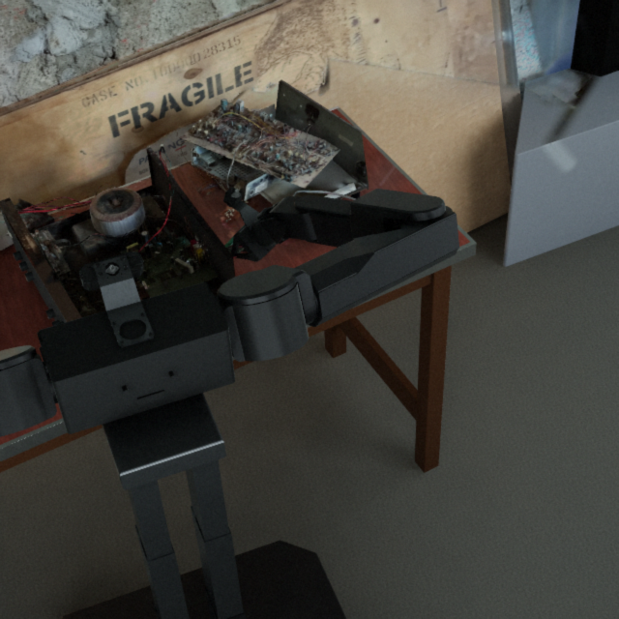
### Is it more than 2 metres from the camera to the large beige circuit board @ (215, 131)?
Yes

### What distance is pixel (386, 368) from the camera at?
2.97 metres

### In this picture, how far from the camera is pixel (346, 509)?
2.90 metres

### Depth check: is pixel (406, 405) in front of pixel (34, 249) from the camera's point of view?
No

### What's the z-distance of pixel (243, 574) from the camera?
2.51 metres

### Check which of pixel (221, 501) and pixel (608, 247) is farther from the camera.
Pixel (608, 247)

